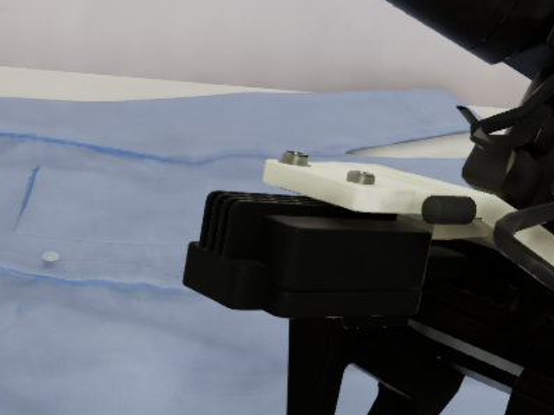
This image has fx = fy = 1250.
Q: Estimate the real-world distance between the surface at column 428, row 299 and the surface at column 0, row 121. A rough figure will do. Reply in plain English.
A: roughly 71 centimetres
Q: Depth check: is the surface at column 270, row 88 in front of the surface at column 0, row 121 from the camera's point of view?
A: nope
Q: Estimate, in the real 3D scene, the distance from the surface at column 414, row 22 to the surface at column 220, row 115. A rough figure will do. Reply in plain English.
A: Estimated: 22 centimetres.
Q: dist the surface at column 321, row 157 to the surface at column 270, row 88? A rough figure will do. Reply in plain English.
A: I get 19 centimetres.
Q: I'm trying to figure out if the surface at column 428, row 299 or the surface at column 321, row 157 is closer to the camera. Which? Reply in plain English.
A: The surface at column 428, row 299 is in front.
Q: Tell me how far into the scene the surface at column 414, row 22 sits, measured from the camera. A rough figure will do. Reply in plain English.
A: 117 centimetres or so.
